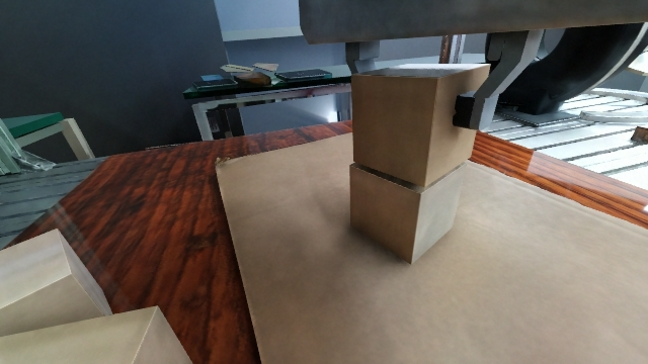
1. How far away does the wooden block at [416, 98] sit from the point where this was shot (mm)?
About 132 millimetres.
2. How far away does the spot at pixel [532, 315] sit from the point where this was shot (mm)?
About 141 millimetres.
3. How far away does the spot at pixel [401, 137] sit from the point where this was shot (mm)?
About 148 millimetres.
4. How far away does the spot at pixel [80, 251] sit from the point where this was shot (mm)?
About 229 millimetres.
